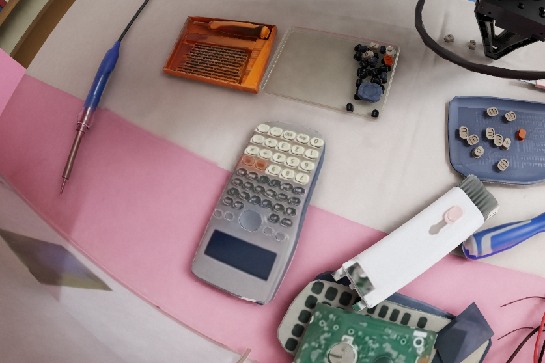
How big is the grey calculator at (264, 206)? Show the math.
True span ≈ 16.0 cm
Endpoints: (228, 293), (299, 124)
Apparent span = √((299 - 228)² + (293 - 124)²) = 183 px
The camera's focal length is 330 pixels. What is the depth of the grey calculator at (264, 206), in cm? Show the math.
Depth = focal length × true span / apparent span = 330 × 16.0 / 183 = 28.9 cm
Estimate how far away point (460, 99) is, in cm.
28.2
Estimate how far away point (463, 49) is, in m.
0.31
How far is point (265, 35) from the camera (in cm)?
35.8
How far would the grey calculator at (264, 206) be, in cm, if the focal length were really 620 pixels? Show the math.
Depth = focal length × true span / apparent span = 620 × 16.0 / 183 = 54.2 cm
